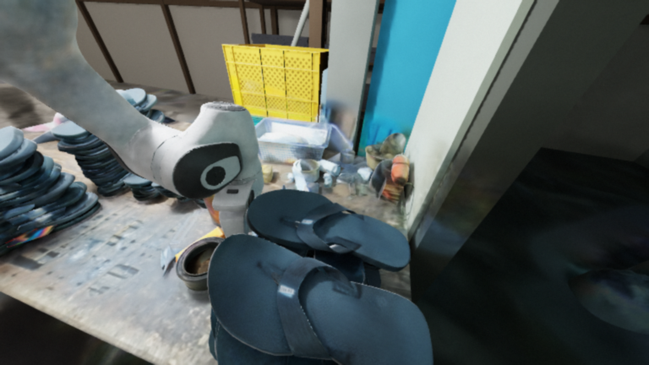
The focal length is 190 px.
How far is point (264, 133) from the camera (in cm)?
92.1
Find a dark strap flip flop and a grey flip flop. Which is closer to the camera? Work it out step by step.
Dark strap flip flop: at (273, 214), depth ≈ 32.5 cm
Grey flip flop: at (18, 155), depth ≈ 40.8 cm
Depths: 32.5 < 40.8
Closer to the camera: dark strap flip flop
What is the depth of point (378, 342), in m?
0.205
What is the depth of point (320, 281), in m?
0.245
